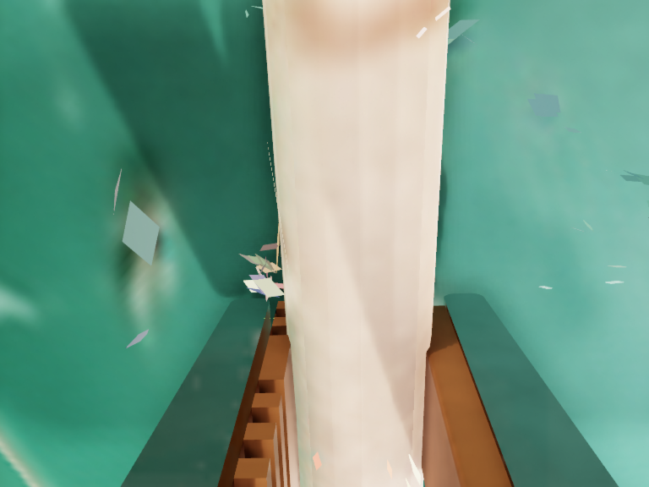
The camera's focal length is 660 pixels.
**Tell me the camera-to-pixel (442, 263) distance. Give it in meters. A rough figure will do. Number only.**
0.08

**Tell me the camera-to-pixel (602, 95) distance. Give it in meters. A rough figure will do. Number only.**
0.07

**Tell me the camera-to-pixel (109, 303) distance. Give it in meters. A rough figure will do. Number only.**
0.08

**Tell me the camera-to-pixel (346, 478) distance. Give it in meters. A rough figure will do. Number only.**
0.06

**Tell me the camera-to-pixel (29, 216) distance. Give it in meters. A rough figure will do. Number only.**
0.07

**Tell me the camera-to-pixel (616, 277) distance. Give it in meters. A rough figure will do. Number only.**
0.08

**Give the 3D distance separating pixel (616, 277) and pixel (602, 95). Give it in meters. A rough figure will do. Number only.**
0.02

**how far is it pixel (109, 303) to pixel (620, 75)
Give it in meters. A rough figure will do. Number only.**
0.06

